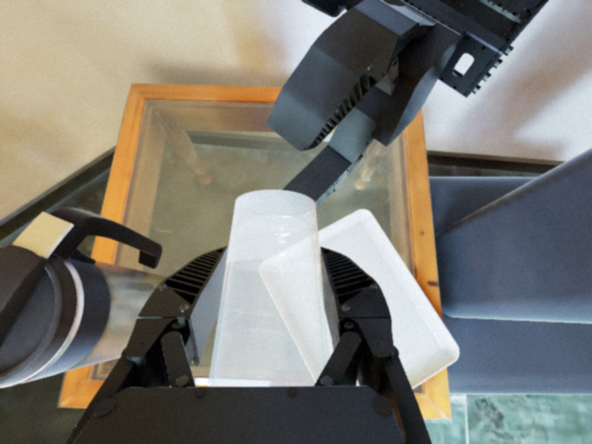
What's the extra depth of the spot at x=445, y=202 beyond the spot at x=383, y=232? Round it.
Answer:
Approx. 16 centimeters
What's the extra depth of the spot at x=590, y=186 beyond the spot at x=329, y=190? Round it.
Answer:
Approx. 4 centimeters
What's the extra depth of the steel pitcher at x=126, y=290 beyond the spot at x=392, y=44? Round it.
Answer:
Approx. 17 centimeters
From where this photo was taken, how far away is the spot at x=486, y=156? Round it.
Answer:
Approx. 93 centimeters
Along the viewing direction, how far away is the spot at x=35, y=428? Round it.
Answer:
Approx. 78 centimeters
